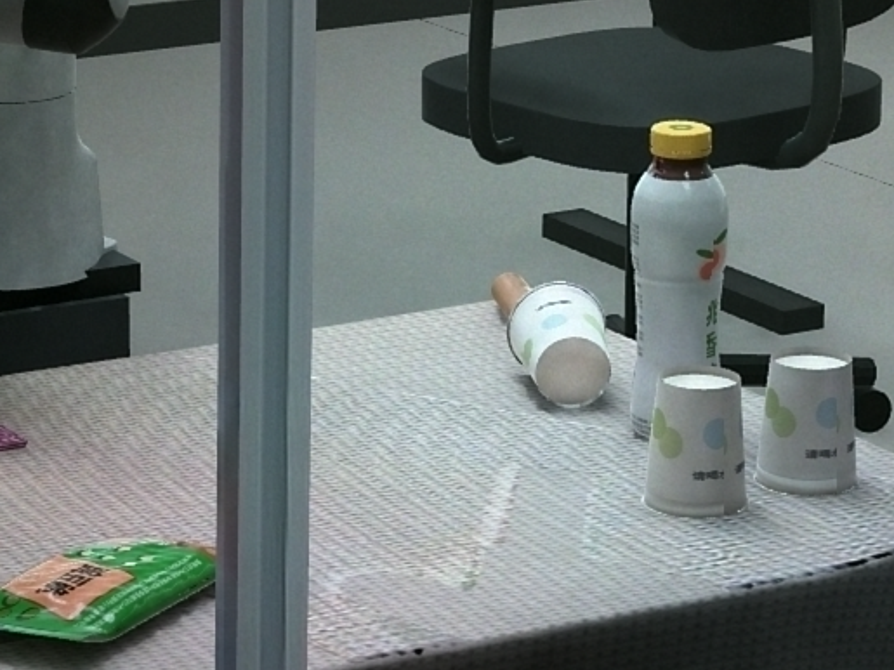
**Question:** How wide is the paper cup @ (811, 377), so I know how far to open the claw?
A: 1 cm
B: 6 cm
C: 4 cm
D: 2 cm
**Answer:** B

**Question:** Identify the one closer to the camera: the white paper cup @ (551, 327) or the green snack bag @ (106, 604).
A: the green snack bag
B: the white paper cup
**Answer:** A

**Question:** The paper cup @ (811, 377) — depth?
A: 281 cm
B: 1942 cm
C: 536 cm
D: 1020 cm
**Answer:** A

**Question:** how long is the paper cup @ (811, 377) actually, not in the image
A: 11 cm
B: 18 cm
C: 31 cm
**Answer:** A

